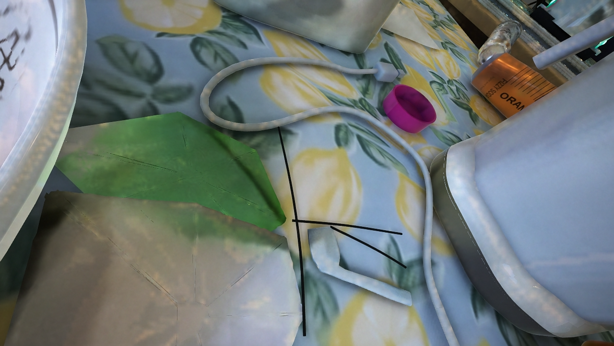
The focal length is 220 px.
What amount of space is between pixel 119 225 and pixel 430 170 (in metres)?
0.234

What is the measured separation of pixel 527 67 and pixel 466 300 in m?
0.363

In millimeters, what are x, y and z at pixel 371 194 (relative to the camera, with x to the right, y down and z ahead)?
(50, 17, 173)

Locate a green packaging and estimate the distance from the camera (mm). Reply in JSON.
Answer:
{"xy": [126, 149], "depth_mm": 117}

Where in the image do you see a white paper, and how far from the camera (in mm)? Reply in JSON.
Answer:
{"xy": [410, 30], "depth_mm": 373}

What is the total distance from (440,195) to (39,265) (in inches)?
9.37

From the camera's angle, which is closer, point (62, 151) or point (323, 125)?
point (62, 151)

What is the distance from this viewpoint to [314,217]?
144mm

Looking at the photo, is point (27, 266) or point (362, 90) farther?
point (362, 90)

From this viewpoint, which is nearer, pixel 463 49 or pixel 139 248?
pixel 139 248

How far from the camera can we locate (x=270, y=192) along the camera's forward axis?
0.451 feet

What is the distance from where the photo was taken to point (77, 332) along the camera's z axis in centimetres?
8.1

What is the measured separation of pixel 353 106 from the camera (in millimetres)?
218

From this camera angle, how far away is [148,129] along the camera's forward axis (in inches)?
4.96

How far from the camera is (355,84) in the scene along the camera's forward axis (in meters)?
0.239

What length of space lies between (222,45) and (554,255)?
0.903 ft

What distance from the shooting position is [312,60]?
0.219 m

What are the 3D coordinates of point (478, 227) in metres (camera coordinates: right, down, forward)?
(0.125, 0.039, 0.160)

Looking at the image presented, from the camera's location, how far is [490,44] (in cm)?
42.7

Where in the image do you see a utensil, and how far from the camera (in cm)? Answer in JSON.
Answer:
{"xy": [325, 237], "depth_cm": 13.7}
